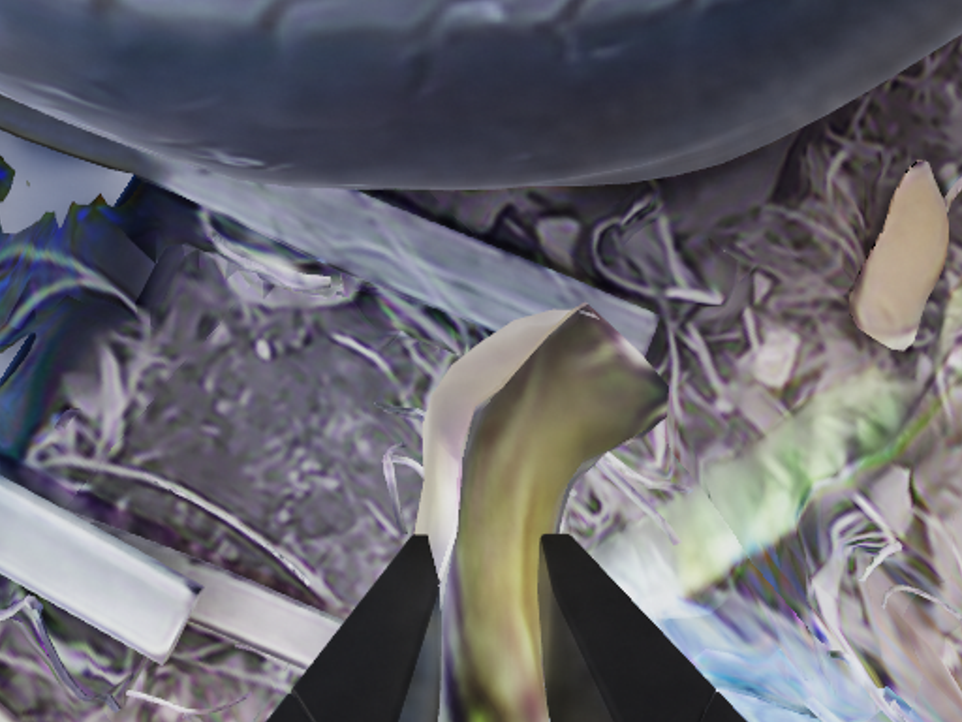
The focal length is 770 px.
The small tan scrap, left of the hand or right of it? right
